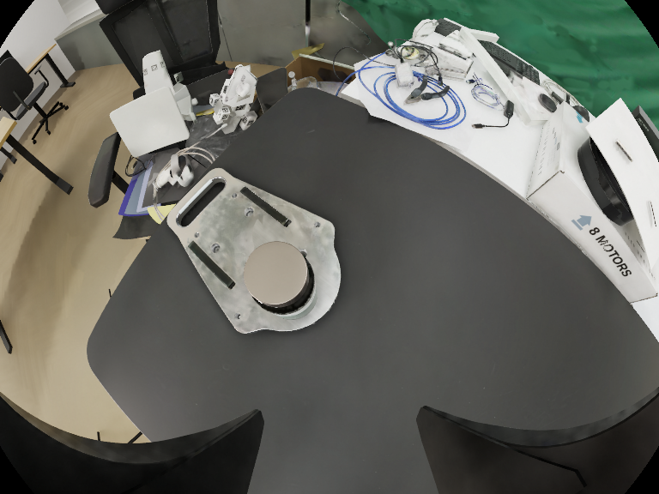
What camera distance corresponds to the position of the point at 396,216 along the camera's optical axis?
0.39 metres

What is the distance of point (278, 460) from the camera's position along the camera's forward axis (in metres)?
0.27

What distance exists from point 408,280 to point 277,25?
1.80 meters

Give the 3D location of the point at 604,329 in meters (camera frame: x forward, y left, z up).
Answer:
(0.313, -0.565, -0.170)

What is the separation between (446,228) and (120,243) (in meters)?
1.53

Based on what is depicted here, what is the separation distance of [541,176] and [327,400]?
55.1 centimetres

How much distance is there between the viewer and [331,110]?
0.46 m

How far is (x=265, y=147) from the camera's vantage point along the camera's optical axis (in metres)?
0.43

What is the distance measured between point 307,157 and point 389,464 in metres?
0.48

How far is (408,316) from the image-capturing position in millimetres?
336

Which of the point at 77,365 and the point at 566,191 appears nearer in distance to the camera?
the point at 566,191

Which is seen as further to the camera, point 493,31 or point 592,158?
point 493,31

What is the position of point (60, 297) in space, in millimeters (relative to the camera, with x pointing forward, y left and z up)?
(1018, 1671, -312)

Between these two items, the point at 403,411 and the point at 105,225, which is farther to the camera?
the point at 105,225

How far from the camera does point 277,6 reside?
1.14 m

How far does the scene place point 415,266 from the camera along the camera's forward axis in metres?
0.36

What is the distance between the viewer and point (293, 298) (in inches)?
8.21
